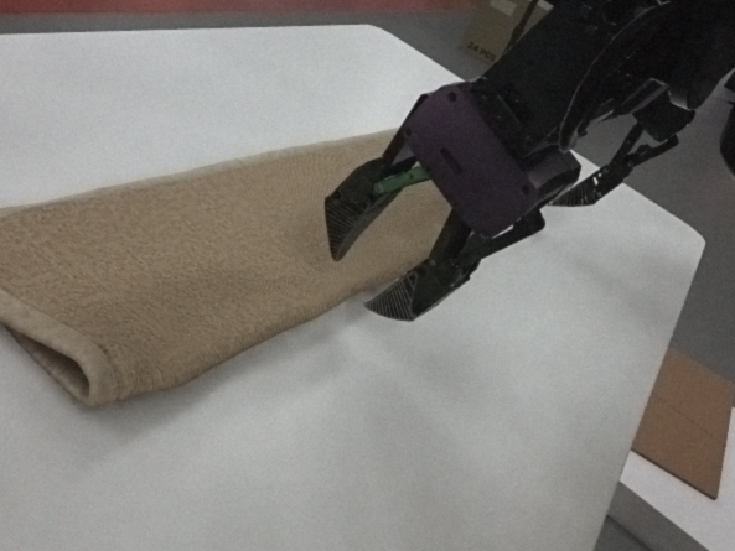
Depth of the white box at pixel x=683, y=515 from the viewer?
68.9 in
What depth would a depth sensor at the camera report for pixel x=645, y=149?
31.2 in
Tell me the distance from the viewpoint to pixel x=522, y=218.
16.2 in
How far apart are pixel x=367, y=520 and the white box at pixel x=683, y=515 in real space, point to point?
62.0 in
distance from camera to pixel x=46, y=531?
12.9 in
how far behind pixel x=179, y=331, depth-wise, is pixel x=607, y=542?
50.4 in
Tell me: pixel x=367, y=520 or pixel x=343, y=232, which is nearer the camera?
pixel x=367, y=520
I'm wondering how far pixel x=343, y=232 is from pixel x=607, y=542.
58.0 in
